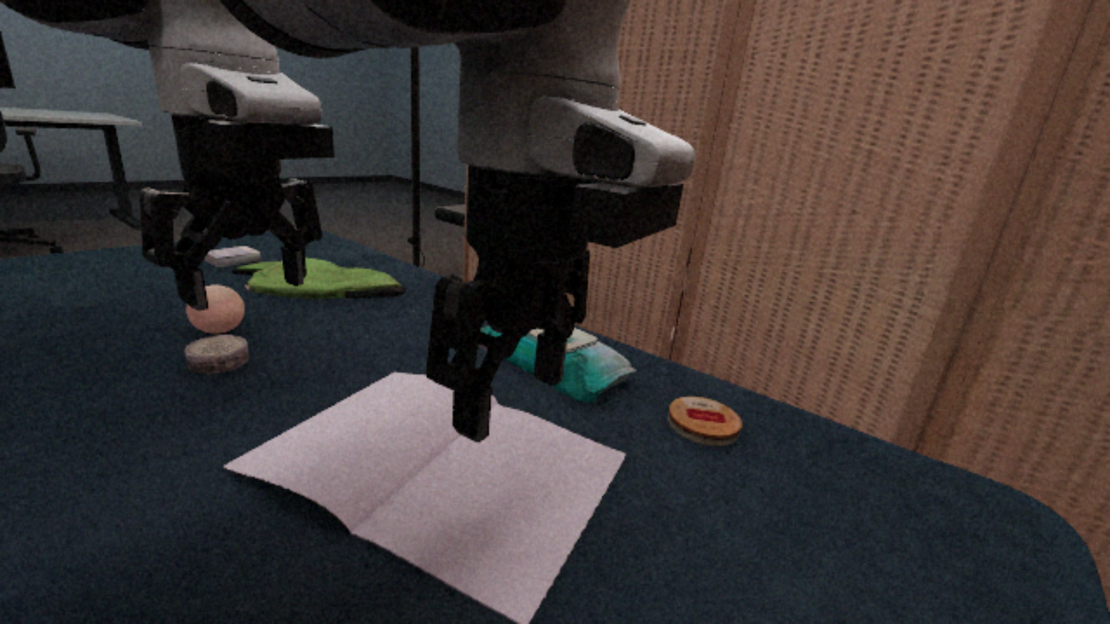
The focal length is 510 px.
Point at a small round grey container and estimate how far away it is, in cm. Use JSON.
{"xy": [222, 345], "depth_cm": 59.2}
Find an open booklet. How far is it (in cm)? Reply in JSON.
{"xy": [415, 498], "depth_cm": 41.5}
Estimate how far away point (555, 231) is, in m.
0.277
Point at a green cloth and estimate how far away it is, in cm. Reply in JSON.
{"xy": [349, 283], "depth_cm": 83.5}
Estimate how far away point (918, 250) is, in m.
0.829
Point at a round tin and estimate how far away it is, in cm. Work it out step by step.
Location: (694, 413)
Edges: (669, 405), (740, 429)
Size in pixels = sqrt((740 - 669)**2 + (429 - 405)**2) = 75 px
Actual size ~ 7.8 cm
Depth = focal length * actual size / size in pixels = 510 * 7.8 / 75 = 53.0 cm
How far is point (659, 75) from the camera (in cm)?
111.9
